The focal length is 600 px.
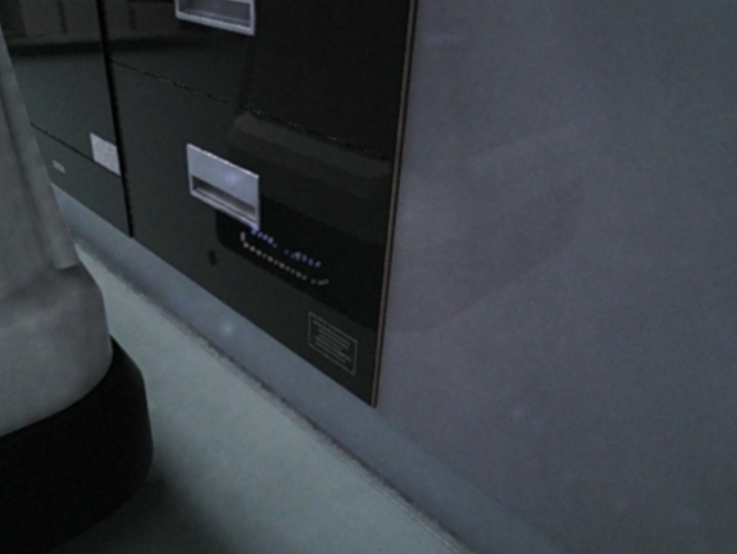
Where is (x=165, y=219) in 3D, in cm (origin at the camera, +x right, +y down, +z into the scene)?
(-32.5, -9.1, 95.1)

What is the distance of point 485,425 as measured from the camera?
60.2 cm

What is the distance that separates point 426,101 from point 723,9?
9.16 inches

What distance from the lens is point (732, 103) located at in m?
0.372

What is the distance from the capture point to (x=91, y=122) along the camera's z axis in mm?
1019

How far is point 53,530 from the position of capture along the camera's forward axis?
1.913 feet

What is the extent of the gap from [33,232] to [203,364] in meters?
0.456

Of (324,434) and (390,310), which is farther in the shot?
(324,434)

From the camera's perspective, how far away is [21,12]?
1085mm

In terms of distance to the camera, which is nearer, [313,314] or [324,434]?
[313,314]

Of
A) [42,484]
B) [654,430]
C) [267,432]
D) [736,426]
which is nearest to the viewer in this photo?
[736,426]

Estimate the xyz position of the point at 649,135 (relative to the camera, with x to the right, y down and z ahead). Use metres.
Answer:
(0.190, -0.096, 0.411)

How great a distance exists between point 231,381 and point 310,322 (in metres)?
0.255

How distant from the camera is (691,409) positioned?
448 mm

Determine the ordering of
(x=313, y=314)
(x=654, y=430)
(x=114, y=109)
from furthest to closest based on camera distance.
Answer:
(x=114, y=109) → (x=313, y=314) → (x=654, y=430)

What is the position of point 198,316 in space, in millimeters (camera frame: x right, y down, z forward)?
(-297, 68, 1032)

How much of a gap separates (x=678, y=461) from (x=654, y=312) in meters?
0.123

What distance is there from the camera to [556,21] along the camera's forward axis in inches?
16.94

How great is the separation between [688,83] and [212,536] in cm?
65.1

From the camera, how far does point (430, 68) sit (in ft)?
1.696

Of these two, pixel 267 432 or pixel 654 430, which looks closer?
pixel 654 430

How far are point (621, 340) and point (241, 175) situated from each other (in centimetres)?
49.3

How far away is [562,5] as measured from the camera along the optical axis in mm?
424
